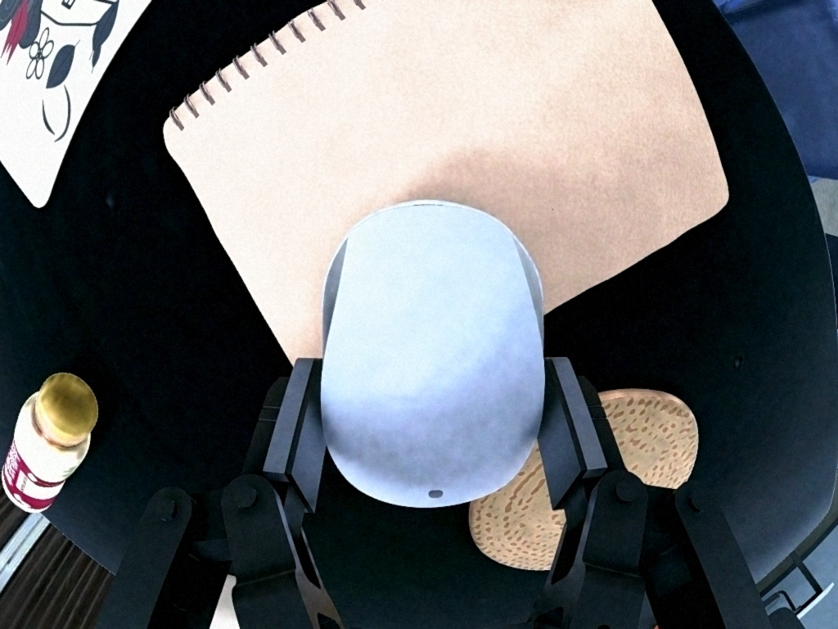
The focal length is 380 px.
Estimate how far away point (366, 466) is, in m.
0.094
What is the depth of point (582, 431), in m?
0.078
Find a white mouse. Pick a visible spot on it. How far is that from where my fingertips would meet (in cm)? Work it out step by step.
Where the fingertips would meet: pixel (433, 385), depth ≈ 10.4 cm
White mouse: pixel (418, 404), depth ≈ 7.6 cm
Forward = object depth - fingertip depth = 7.6 - 10.4 = -2.8 cm
Right of the fingertips ≈ -0.4 cm
Down from the fingertips ≈ -0.1 cm
Distance = √(forward² + right² + down²) = √((-2.8)² + (-0.4)² + (-0.1)²) = 2.8 cm
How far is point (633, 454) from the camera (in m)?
0.179
